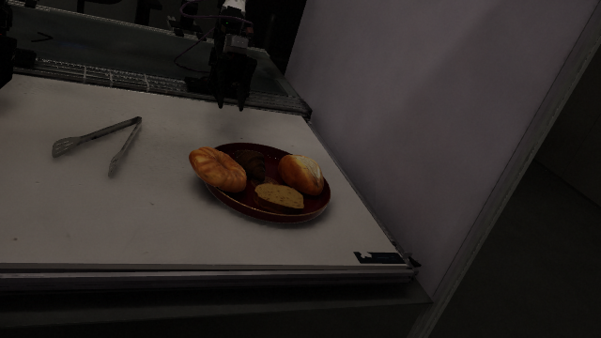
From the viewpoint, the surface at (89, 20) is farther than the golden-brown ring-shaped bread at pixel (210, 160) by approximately 75 cm.
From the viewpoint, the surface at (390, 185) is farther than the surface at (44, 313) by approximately 47 cm.
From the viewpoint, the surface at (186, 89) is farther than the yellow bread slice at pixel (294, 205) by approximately 45 cm.
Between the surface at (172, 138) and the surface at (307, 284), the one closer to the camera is the surface at (307, 284).
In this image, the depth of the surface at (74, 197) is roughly 91 cm.
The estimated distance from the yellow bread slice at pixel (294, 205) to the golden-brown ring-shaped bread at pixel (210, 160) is 20 cm.
